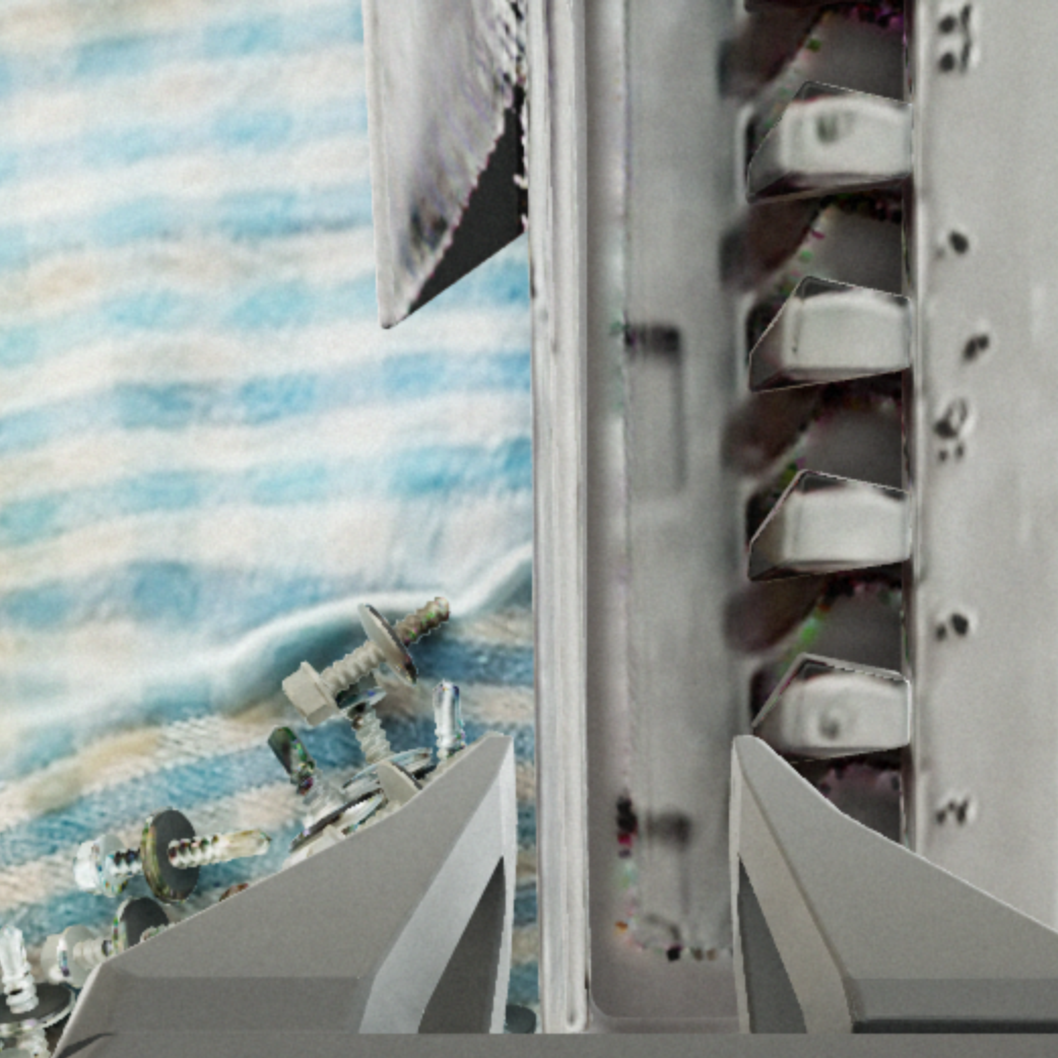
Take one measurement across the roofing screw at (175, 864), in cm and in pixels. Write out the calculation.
Real span ≈ 1.3 cm
Edge pixels: (152, 814), (189, 895)
Apparent span = √((189 − 152)² + (895 − 814)²) = 89 px
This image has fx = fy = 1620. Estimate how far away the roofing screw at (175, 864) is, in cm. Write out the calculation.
Distance = focal length × real span / apparent span = 1620 × 1.3 / 89 = 23.7 cm
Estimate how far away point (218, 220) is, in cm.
23.0
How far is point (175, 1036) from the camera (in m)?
0.099
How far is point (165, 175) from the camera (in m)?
0.230
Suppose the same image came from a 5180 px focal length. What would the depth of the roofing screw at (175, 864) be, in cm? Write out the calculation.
Distance = focal length × real span / apparent span = 5180 × 1.3 / 89 = 75.7 cm
